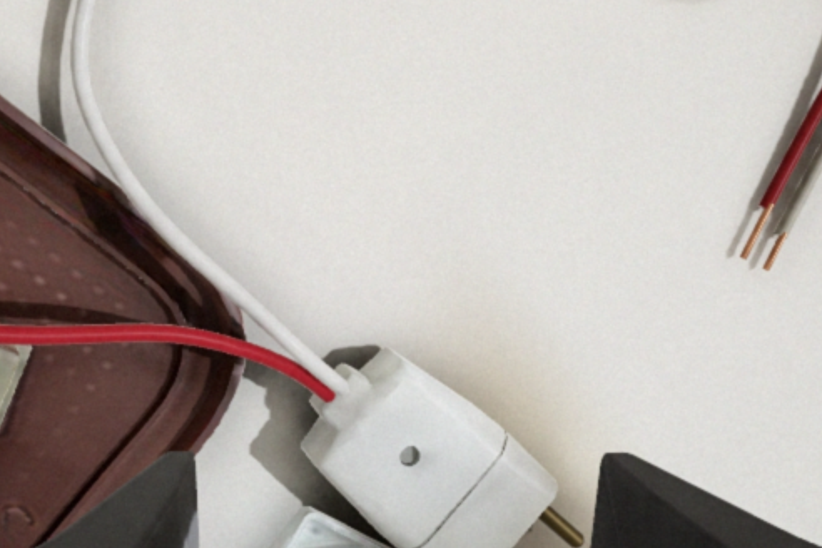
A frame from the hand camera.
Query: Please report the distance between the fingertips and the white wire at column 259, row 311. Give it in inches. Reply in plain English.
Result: I estimate 4.8 inches.
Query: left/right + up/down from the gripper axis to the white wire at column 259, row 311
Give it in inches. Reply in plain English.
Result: The alignment correction needed for the white wire at column 259, row 311 in gripper coordinates is 0.7 inches to the left and 1.4 inches down.
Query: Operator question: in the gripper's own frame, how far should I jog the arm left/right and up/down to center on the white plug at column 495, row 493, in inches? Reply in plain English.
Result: In the gripper's frame, pointing the fingers straight at the white plug at column 495, row 493 calls for a shift of 1.3 inches to the right and 3.3 inches down.
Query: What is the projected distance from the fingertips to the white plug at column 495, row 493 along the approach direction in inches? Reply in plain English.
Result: About 4.8 inches, forward only.
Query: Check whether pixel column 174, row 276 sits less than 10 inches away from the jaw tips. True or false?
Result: True
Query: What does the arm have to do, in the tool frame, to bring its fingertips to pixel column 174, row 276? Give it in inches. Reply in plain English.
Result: Measured from the fingertips in the gripper's own frame, pixel column 174, row 276 lies 1.4 inches to the left, 1.4 inches down and 5.1 inches forward.
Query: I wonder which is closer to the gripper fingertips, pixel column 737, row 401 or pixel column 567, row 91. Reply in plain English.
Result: That would be pixel column 567, row 91.
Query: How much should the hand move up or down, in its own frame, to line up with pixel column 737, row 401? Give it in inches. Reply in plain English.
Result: In the gripper frame, the vertical correction needed to align with pixel column 737, row 401 is 3.3 inches down.
